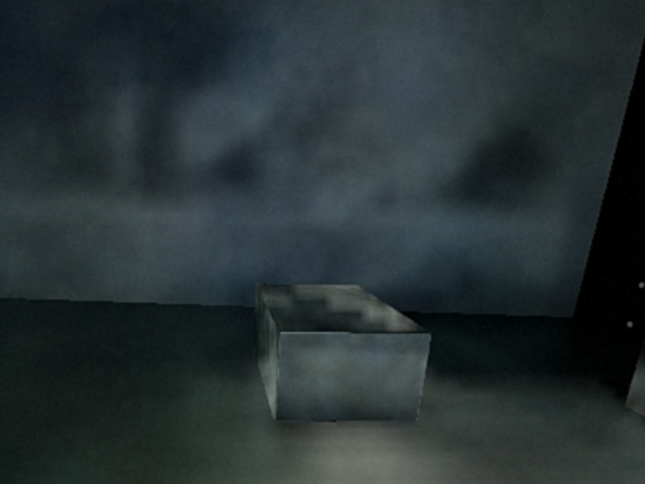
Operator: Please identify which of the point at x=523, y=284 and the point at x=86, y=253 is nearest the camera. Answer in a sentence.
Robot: The point at x=86, y=253 sits closer.
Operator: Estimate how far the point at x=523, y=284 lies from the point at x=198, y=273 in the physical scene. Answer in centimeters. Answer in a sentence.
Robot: I get 30.0cm.
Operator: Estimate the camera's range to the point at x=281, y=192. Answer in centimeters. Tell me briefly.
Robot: About 38.7cm.
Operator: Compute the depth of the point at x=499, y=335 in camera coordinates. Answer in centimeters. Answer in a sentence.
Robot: The point at x=499, y=335 sits about 36.7cm away.
